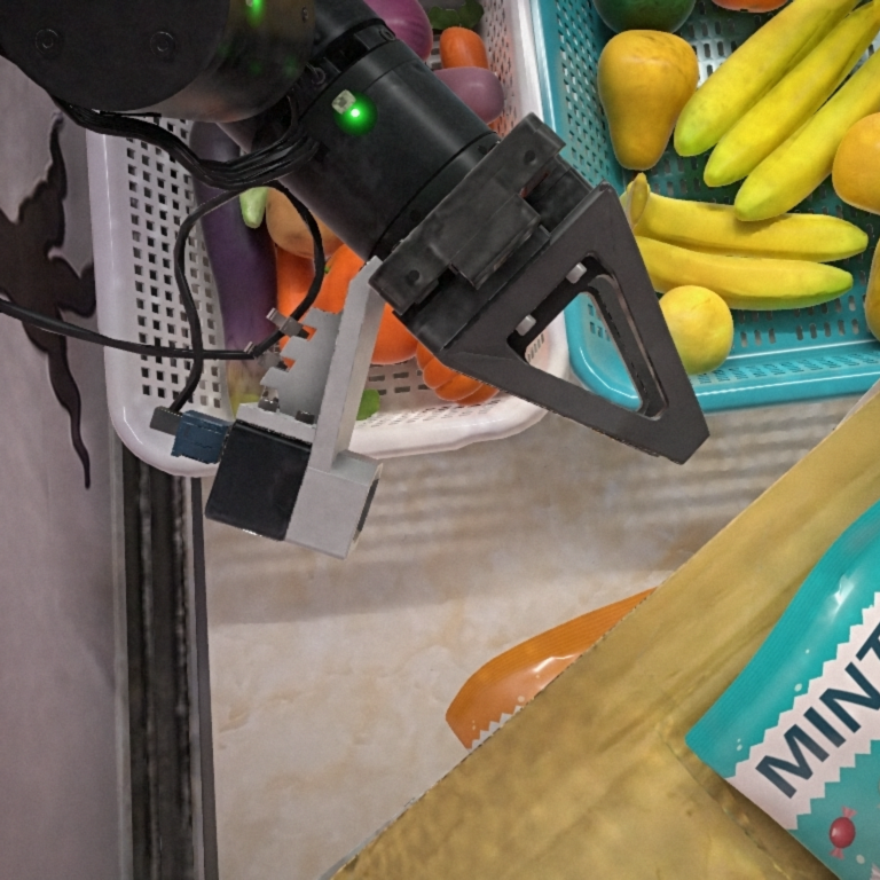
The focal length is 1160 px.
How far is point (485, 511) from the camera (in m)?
0.744
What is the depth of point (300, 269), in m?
0.745
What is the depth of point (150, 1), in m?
0.258
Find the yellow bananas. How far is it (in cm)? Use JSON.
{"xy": [796, 72], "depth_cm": 73.0}
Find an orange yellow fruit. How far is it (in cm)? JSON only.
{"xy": [879, 149], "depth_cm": 68.6}
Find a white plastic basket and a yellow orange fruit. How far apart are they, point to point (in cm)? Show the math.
White plastic basket: at (103, 202), depth ≈ 67.6 cm
Yellow orange fruit: at (653, 60), depth ≈ 70.6 cm
Difference in the image plane ≈ 33.6 cm
Depth difference = 70.6 - 67.6 = 3.0 cm
Distance = √(difference in the image plane² + depth difference²) = √(33.6² + 3.0²) = 33.7 cm
